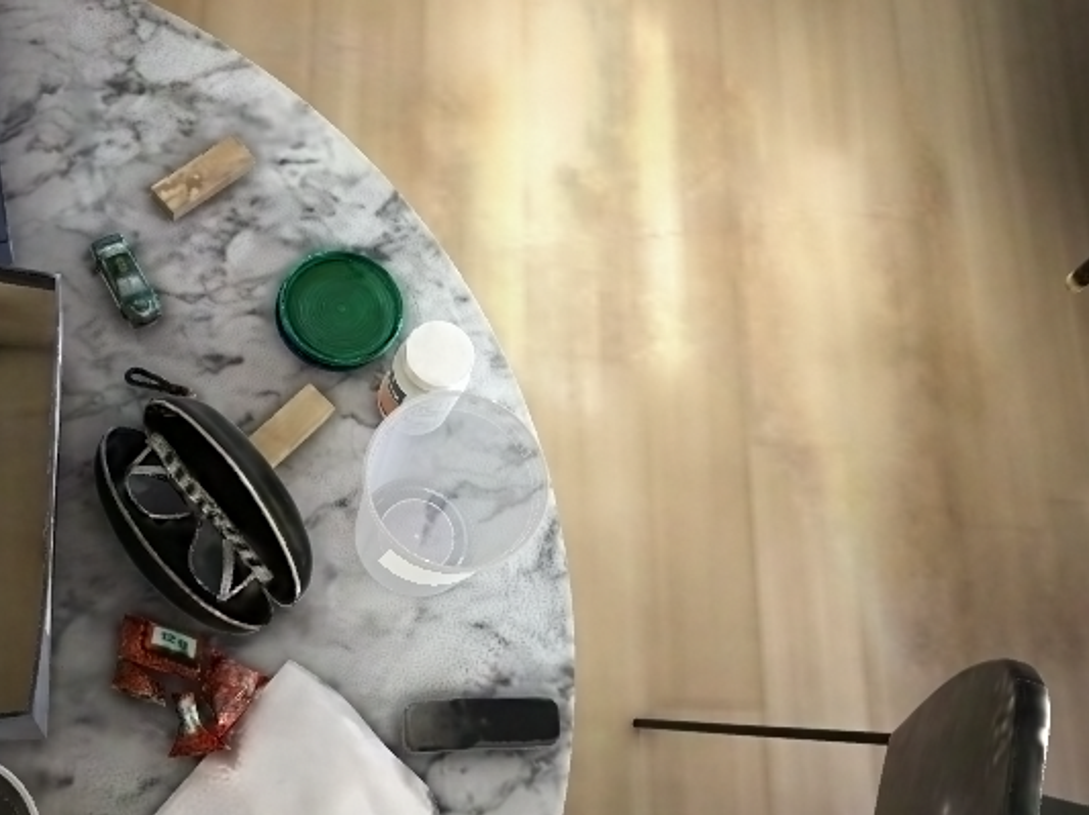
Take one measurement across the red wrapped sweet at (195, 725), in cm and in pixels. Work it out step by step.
Physical size ≈ 3.9 cm
Edge pixels: (192, 692), (198, 753)
Size in pixels = sqrt((198 - 192)^2 + (753 - 692)^2) = 61 px
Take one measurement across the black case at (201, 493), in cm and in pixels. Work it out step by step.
Physical size ≈ 10.3 cm
Edge pixels: (125, 551), (259, 451)
Size in pixels = sqrt((259 - 125)^2 + (551 - 451)^2) = 167 px
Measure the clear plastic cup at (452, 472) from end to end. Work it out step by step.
Physical size ≈ 12.9 cm
Edge pixels: (452, 390), (452, 586)
Size in pixels = 586 - 390 = 196 px
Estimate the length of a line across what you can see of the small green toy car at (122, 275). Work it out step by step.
Physical size ≈ 7.2 cm
Edge pixels: (102, 237), (149, 326)
Size in pixels = sqrt((149 - 102)^2 + (326 - 237)^2) = 101 px
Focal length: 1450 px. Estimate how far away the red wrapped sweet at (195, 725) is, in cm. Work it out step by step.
Depth = focal length * physical size / size in pixels = 1450 * 3.9 / 61 = 92.7 cm
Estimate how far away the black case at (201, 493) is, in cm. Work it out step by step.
Depth = focal length * physical size / size in pixels = 1450 * 10.3 / 167 = 89.4 cm
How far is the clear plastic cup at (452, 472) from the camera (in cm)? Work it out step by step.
Depth = focal length * physical size / size in pixels = 1450 * 12.9 / 196 = 95.4 cm
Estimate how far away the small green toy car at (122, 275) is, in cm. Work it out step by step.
Depth = focal length * physical size / size in pixels = 1450 * 7.2 / 101 = 103.4 cm
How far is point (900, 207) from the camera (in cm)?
215.5
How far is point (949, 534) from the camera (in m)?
1.99
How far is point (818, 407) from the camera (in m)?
2.00
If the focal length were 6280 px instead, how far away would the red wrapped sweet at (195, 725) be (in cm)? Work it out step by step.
Depth = focal length * physical size / size in pixels = 6280 * 3.9 / 61 = 401.5 cm
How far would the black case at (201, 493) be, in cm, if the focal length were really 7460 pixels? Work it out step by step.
Depth = focal length * physical size / size in pixels = 7460 * 10.3 / 167 = 460.1 cm
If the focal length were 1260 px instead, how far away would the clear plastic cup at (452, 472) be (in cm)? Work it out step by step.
Depth = focal length * physical size / size in pixels = 1260 * 12.9 / 196 = 82.9 cm
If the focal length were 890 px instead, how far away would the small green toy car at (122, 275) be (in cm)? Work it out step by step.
Depth = focal length * physical size / size in pixels = 890 * 7.2 / 101 = 63.4 cm
